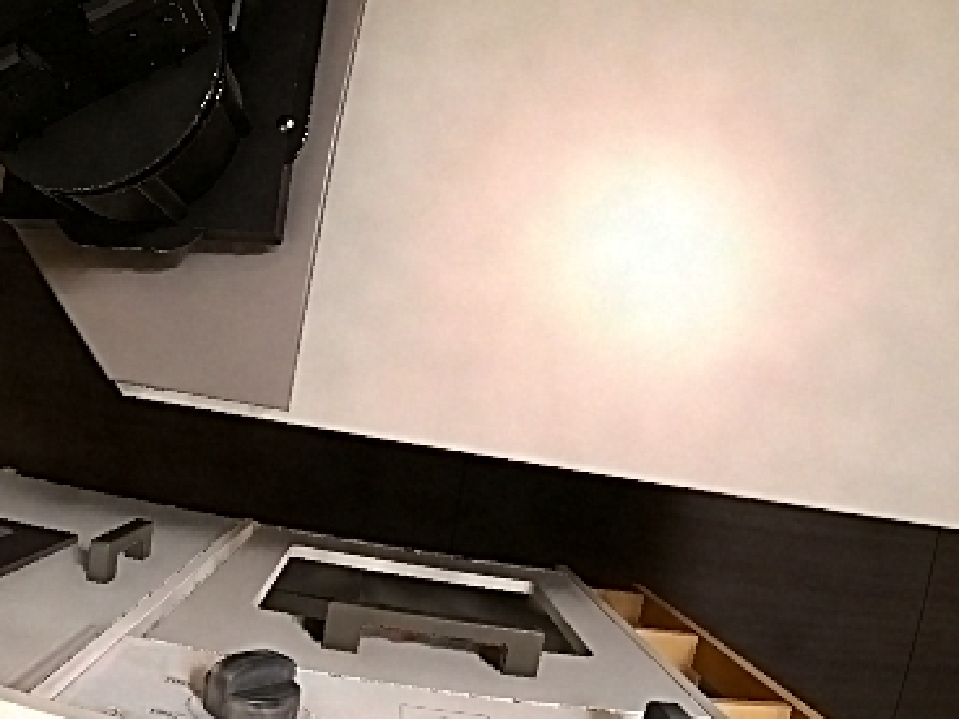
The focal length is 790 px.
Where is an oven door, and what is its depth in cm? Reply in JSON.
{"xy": [342, 631], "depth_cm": 41.2}
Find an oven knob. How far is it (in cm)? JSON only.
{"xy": [241, 683], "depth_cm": 29.6}
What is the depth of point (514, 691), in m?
0.388
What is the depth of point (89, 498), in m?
0.699
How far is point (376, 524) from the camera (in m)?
0.799
